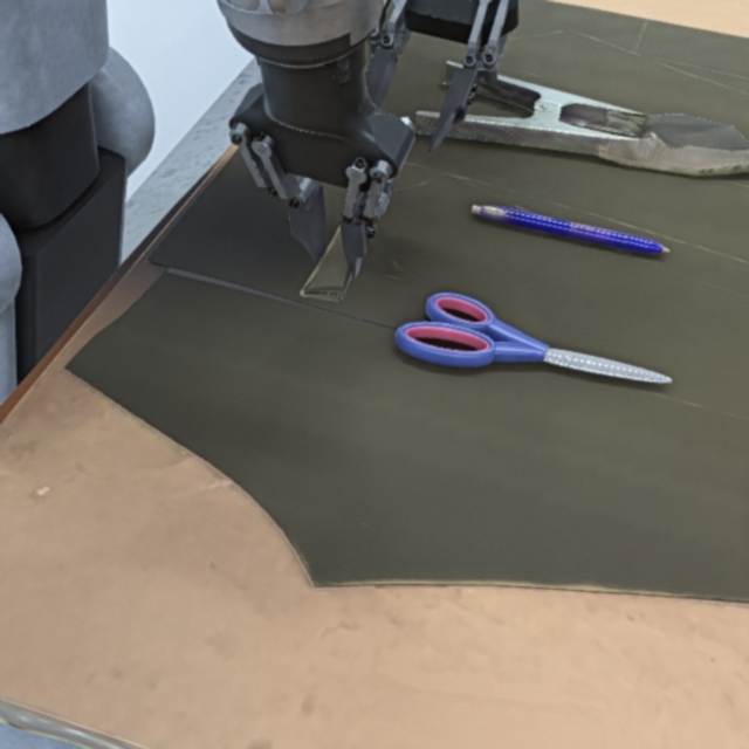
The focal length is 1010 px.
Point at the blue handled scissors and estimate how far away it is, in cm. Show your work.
Position in the image: (508, 338)
Opposite edges: (419, 321), (666, 383)
Apparent size = √((666 − 419)² + (383 − 321)²) = 255 px
Actual size ≈ 16.8 cm
Depth = focal length × actual size / apparent size = 1010 × 16.8 / 255 = 66.5 cm
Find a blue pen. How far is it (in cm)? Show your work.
Position in the image: (521, 219)
Opposite edges: (471, 207), (669, 250)
Apparent size = √((669 − 471)² + (250 − 207)²) = 203 px
Actual size ≈ 15.4 cm
Depth = focal length × actual size / apparent size = 1010 × 15.4 / 203 = 76.6 cm
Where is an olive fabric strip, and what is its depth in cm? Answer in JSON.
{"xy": [336, 266], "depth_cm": 59.4}
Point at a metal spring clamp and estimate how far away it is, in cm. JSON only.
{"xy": [552, 114], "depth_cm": 87.4}
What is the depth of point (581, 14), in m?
1.07
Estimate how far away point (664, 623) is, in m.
0.54
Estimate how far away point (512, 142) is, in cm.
86.8
